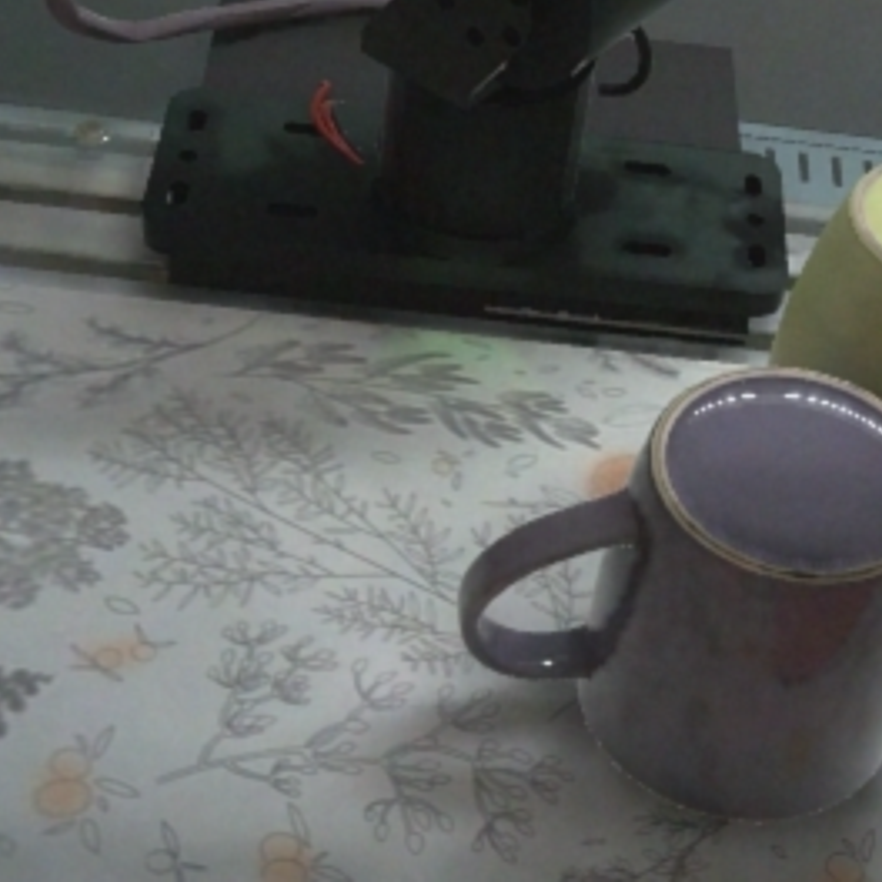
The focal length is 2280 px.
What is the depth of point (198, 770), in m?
0.57
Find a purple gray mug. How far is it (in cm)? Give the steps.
Position in the image: (796, 566)
Endpoints: (606, 755), (878, 398)
Apparent size = sqrt((878 - 606)^2 + (755 - 398)^2) = 449 px
Real size: about 11.5 cm
Distance = focal length * real size / apparent size = 2280 * 11.5 / 449 = 58.4 cm
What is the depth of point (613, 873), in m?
0.56
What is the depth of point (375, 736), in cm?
58.4
